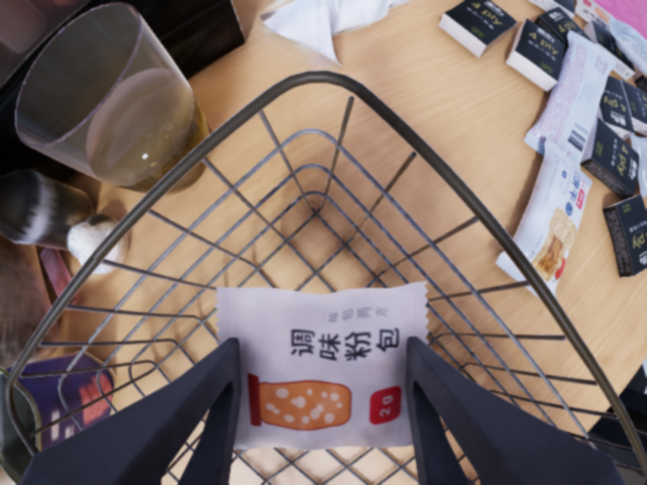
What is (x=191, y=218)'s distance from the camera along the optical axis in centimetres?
22.2

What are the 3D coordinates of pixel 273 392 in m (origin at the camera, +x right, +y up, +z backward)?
(-0.016, -0.049, -0.098)

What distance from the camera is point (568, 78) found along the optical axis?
203mm

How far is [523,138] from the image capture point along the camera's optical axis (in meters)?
0.22

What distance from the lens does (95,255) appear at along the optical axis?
9.7 cm

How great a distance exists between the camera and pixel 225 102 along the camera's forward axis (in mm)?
233

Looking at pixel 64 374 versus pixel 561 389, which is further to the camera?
pixel 561 389

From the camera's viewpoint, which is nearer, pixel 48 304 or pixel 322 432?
pixel 322 432

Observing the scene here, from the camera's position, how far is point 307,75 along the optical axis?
0.338 ft

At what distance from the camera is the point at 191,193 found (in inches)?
8.83

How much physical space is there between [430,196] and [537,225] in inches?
3.10

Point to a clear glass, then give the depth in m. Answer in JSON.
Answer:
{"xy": [110, 110], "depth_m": 0.106}

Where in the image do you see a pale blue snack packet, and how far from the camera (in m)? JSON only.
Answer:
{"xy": [567, 182], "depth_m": 0.190}

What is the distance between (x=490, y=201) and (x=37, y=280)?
38.1 centimetres

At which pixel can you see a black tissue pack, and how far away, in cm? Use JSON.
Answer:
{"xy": [481, 18], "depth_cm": 21.4}

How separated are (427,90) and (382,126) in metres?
0.05

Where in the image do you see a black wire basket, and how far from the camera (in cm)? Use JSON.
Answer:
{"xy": [76, 282], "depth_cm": 9.6}

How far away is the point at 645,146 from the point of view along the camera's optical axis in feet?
0.62

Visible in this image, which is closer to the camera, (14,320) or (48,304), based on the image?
(14,320)

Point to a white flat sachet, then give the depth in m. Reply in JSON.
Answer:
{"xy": [339, 374], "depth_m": 0.097}

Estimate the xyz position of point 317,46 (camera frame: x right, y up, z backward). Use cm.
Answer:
(-0.4, 15.0, -22.0)

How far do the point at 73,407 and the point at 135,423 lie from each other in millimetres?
184
